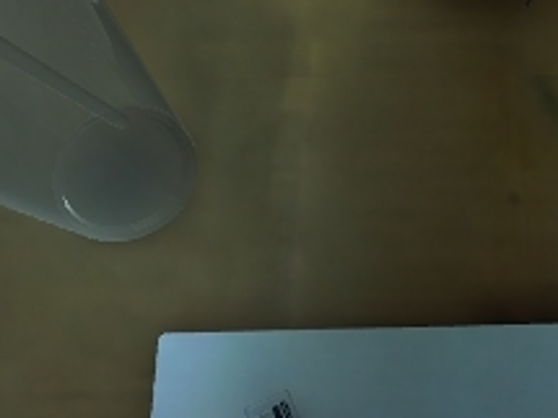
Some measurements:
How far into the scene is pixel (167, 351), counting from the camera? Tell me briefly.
From the lens, pixel (167, 351) is about 8.0 inches away.
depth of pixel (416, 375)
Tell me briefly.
The distance between the lens and pixel (416, 375) is 6.8 inches.
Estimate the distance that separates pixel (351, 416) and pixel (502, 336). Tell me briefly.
The distance separating pixel (351, 416) and pixel (502, 336) is roughly 2.5 inches.
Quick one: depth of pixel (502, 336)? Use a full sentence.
The distance from the camera to pixel (502, 336) comes out to 6.7 inches.
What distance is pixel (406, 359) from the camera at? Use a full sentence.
As far as I can tell, pixel (406, 359) is 6.9 inches from the camera.
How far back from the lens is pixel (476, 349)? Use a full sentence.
As far as I can tell, pixel (476, 349) is 6.7 inches from the camera.
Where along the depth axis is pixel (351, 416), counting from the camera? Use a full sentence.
Seen from the camera, pixel (351, 416) lies at a depth of 6.8 inches.
